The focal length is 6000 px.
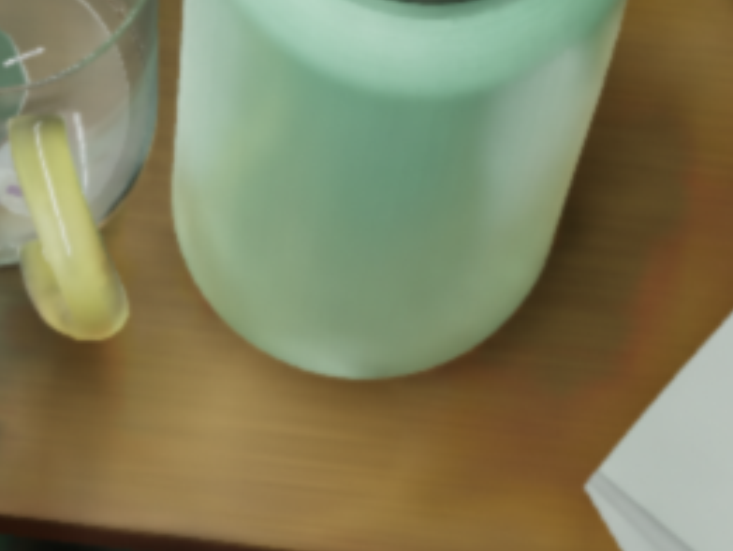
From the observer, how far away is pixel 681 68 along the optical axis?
4.177ft

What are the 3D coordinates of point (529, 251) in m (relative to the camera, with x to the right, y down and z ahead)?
(0.033, -0.005, 1.207)

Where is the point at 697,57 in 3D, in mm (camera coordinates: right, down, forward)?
(70, -46, 1274)

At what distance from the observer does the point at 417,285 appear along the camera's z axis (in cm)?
118.5

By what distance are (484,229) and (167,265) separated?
11.3 centimetres

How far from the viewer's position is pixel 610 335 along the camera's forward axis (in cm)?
125.6

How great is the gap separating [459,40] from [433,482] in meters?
0.202

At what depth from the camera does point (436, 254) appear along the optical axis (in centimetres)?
116.7

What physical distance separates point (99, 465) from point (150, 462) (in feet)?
0.034

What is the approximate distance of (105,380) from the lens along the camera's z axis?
1.247m

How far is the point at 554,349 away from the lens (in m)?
1.255

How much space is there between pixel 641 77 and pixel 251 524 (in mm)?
128

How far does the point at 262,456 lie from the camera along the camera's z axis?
1.245 m

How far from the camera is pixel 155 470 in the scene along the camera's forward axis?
124.3 centimetres

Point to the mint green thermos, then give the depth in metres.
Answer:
(453, 133), 1.097 metres
